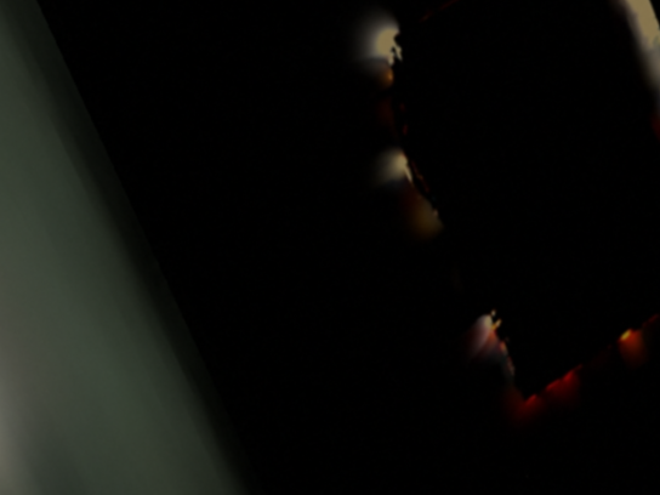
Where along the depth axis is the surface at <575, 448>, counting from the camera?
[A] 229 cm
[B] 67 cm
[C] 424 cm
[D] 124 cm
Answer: C
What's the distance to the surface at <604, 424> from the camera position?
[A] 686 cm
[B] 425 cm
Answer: B
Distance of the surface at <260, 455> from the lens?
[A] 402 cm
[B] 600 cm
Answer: A
